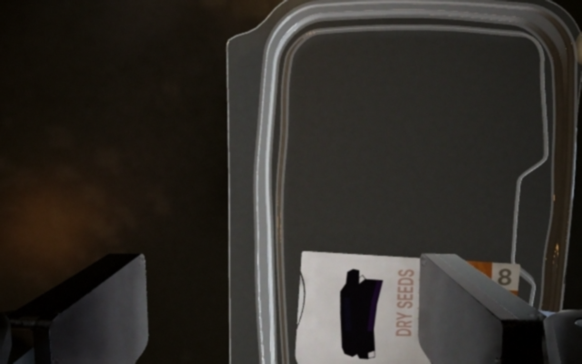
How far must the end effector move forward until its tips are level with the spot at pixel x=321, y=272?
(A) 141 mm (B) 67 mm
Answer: B
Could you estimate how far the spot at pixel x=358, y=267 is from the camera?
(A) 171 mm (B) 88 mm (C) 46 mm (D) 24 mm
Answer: A
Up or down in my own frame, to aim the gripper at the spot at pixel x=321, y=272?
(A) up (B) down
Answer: B
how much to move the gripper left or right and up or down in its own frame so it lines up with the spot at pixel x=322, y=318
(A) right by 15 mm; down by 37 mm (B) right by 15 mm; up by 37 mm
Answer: A
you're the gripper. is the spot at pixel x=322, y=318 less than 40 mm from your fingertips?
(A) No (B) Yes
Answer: A
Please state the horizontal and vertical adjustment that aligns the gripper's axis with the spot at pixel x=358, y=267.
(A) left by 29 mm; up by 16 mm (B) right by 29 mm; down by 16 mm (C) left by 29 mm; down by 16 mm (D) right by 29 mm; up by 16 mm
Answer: B
